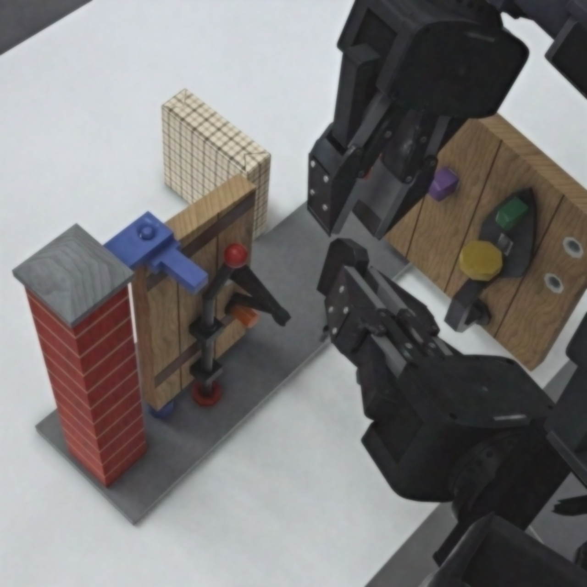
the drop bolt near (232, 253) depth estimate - 64.1 cm.
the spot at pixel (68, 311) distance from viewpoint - 53.0 cm.
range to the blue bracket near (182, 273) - 57.7 cm.
